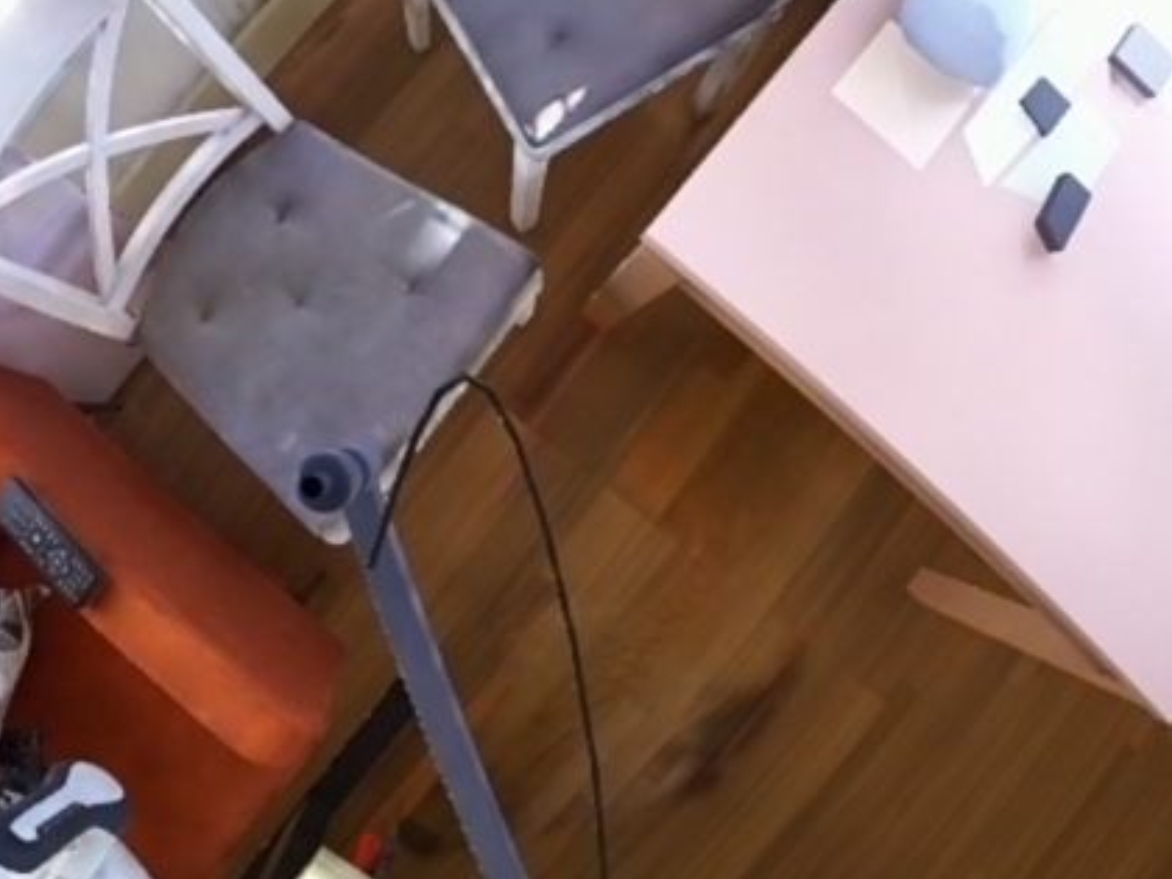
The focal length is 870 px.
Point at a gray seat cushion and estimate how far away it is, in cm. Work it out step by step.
Pixel: (266, 352)
Edges: (217, 433), (408, 181)
Apparent size = sqrt((408 - 217)^2 + (433 - 181)^2) = 316 px
Physical size: about 39.0 cm
Depth = focal length * physical size / apparent size = 870 * 39.0 / 316 = 107.4 cm
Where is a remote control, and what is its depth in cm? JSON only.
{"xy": [76, 587], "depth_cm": 81.4}
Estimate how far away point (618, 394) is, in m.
1.546
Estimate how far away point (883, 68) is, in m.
0.820
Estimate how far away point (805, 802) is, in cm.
155.9
